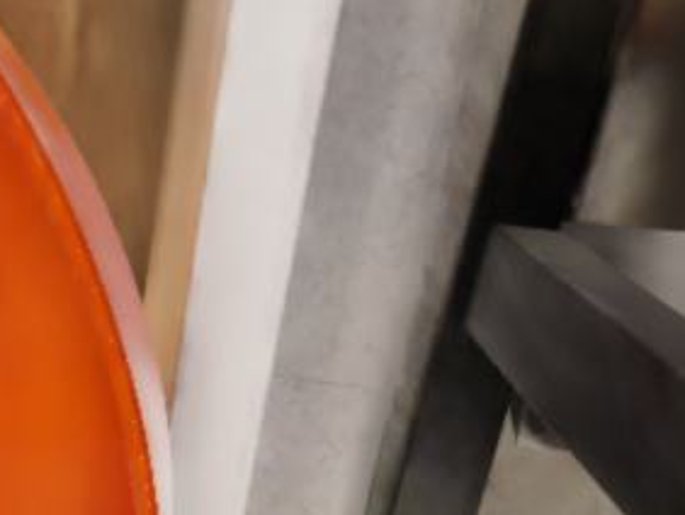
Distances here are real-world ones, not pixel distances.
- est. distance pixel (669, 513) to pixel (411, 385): 28.9 cm
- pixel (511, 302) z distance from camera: 62.3 cm
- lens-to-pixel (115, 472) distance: 13.2 cm
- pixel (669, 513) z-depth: 44.5 cm
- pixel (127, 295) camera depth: 11.5 cm
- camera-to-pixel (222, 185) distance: 12.2 cm
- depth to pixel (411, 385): 71.8 cm
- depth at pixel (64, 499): 13.8 cm
